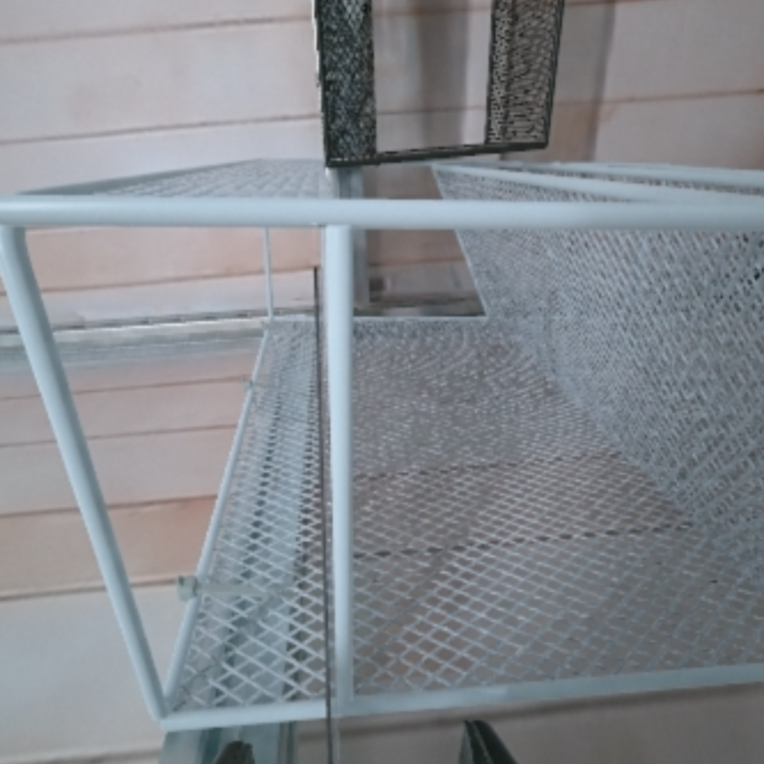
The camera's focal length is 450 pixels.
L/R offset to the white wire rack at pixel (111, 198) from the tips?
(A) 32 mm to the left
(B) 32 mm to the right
A
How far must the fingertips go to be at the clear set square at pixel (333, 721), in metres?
0.023 m
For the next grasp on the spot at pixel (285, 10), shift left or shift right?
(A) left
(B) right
A
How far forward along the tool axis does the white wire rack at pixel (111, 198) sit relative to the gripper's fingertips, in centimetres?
0.8 cm
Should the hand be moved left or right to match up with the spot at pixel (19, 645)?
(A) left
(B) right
A
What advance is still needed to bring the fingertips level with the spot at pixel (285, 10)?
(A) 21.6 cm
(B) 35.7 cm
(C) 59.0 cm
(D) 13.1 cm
B
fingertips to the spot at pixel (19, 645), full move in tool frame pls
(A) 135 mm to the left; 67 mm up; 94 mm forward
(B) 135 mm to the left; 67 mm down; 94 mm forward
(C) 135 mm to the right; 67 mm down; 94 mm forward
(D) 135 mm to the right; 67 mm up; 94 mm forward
B
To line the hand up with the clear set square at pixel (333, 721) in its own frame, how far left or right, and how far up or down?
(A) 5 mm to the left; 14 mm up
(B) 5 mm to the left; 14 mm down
B
